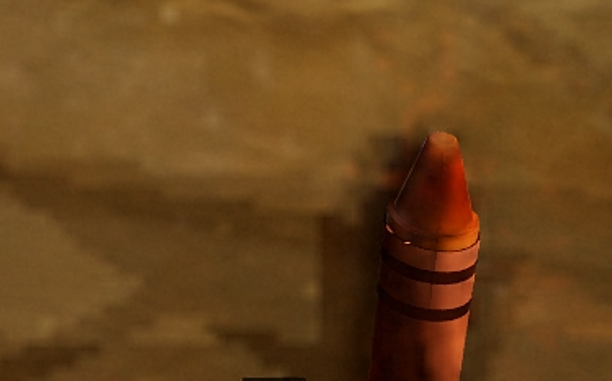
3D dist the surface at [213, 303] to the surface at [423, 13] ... 0.047 meters
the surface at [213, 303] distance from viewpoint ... 0.185 meters
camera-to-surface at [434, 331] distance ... 0.182 meters
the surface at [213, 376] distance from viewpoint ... 0.193 meters
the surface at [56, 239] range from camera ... 0.178 meters
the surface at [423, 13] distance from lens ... 0.162 meters
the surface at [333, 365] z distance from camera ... 0.193 meters
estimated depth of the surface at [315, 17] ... 0.161 meters
